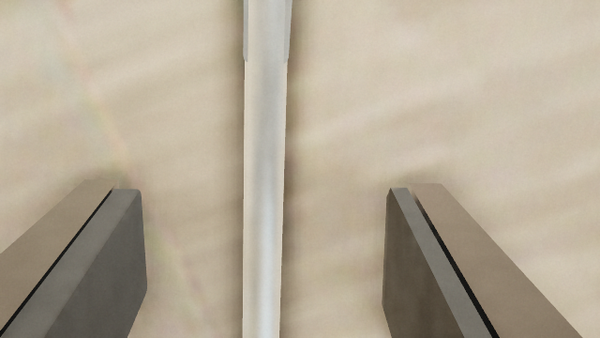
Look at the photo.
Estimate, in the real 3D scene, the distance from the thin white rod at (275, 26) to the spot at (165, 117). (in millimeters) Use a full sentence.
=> As the crow flies, the thin white rod at (275, 26) to the spot at (165, 117) is 21 mm.
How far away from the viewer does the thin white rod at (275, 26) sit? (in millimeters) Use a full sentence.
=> The camera is separated from the thin white rod at (275, 26) by 72 mm.
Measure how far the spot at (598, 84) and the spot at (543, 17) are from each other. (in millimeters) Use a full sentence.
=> In the real scene, the spot at (598, 84) and the spot at (543, 17) are separated by 13 mm, point to point.
